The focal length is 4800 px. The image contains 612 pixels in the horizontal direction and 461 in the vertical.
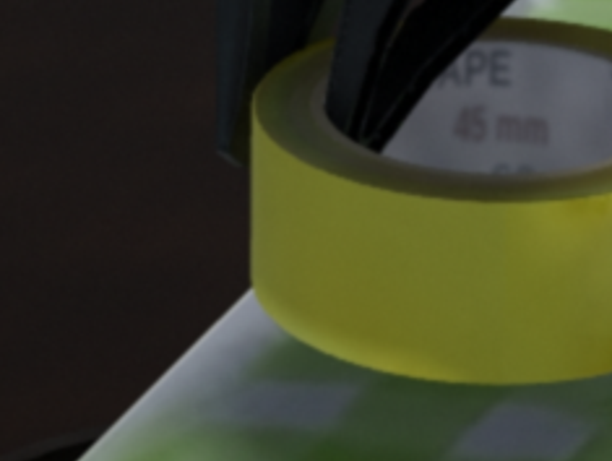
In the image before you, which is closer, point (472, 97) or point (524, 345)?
point (524, 345)

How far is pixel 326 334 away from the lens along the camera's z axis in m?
1.05

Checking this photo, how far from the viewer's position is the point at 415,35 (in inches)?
42.88

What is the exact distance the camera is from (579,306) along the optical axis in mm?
1030

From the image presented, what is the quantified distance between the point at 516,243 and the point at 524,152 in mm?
93

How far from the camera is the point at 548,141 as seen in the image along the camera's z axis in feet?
3.64

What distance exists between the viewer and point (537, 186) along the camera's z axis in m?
1.03

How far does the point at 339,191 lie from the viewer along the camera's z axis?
1030 mm

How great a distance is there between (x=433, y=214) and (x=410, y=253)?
0.01 meters

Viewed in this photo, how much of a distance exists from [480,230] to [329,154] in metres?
0.04

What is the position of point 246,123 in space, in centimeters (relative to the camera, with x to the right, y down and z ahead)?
(-1.3, -2.4, 107.8)

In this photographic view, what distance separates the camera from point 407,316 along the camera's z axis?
40.65 inches

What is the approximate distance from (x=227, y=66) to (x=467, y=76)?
0.204ft

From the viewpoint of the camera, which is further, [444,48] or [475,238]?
[444,48]

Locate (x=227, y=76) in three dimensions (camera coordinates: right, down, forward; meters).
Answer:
(-0.017, -0.034, 1.075)

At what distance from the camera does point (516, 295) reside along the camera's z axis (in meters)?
1.03

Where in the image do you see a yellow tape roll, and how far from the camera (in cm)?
[464, 261], 102.4 cm
